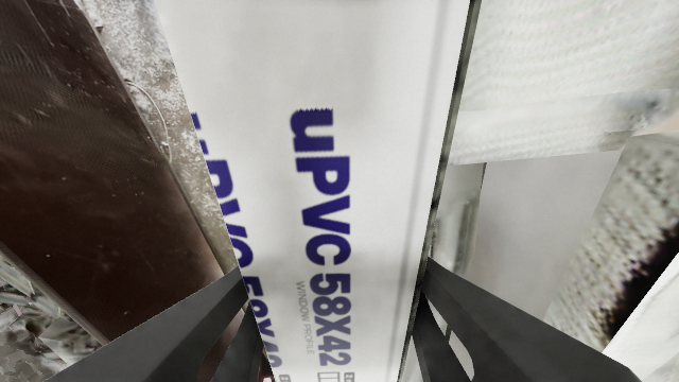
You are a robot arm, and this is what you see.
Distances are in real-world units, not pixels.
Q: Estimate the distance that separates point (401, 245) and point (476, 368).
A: 31 mm.
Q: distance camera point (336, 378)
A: 103 mm.
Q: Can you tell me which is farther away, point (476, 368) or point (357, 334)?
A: Point (357, 334).
